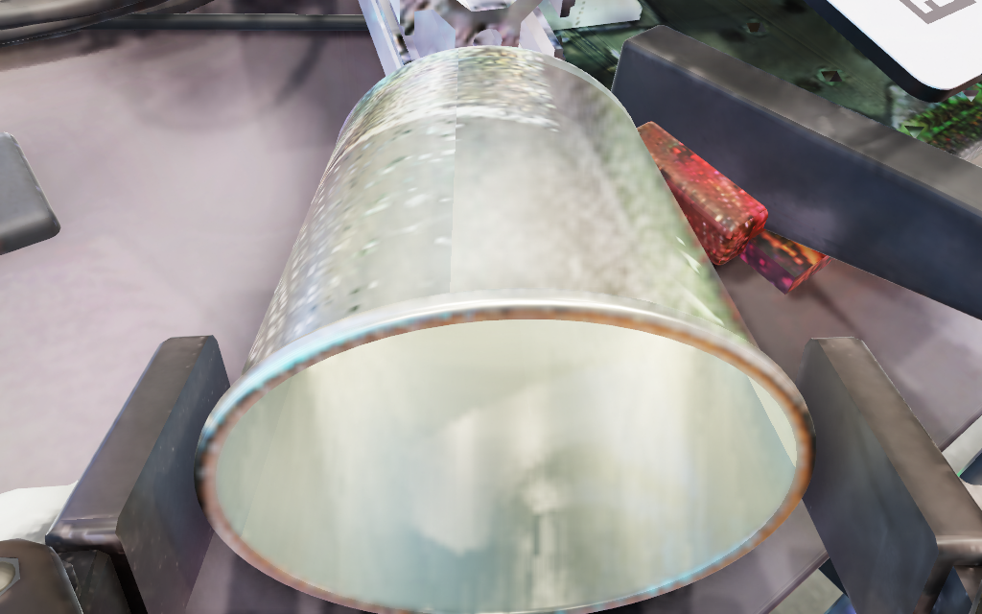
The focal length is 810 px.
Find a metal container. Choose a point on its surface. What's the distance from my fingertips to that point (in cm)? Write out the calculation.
Where the fingertips would meet: pixel (513, 340), depth: about 12.5 cm
Metal container: pixel (455, 293), depth: about 7.4 cm
Ahead = object depth - fingertip depth = 7.4 - 12.5 = -5.1 cm
Right of the fingertips: about -0.7 cm
Down from the fingertips: about -0.6 cm
Straight-line distance = sqrt(ahead^2 + right^2 + down^2) = sqrt((-5.1)^2 + (-0.7)^2 + (-0.6)^2) = 5.2 cm
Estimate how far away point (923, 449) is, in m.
0.090
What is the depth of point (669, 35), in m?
0.177
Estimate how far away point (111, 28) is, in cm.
20.4
